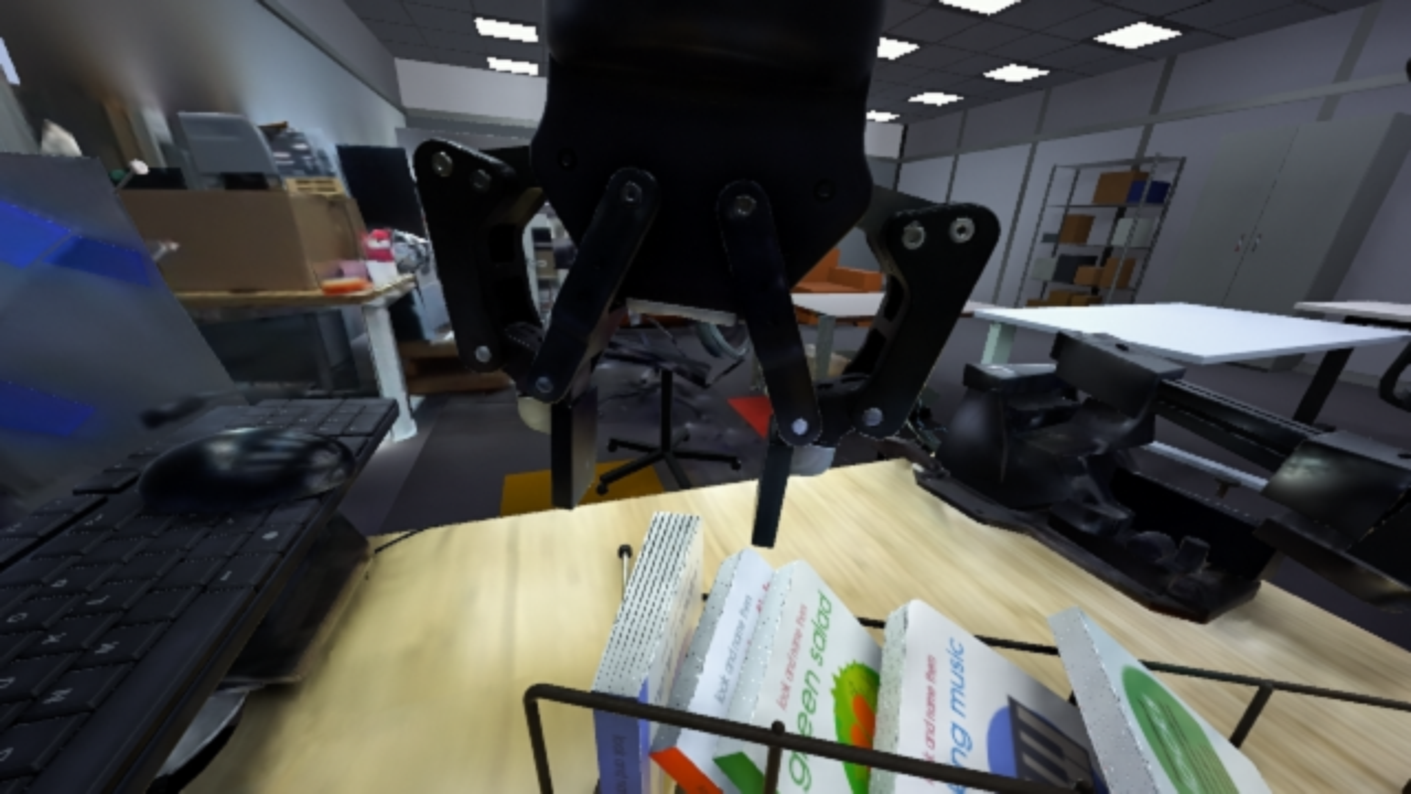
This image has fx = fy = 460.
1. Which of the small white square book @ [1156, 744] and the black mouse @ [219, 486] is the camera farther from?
Of the small white square book @ [1156, 744] and the black mouse @ [219, 486], the one with the larger depth is the black mouse.
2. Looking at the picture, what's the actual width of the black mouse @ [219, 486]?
For the black mouse @ [219, 486], the width is 45 millimeters.
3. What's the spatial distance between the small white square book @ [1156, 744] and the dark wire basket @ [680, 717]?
Straight-line distance, the small white square book @ [1156, 744] to the dark wire basket @ [680, 717]: 162 millimeters.
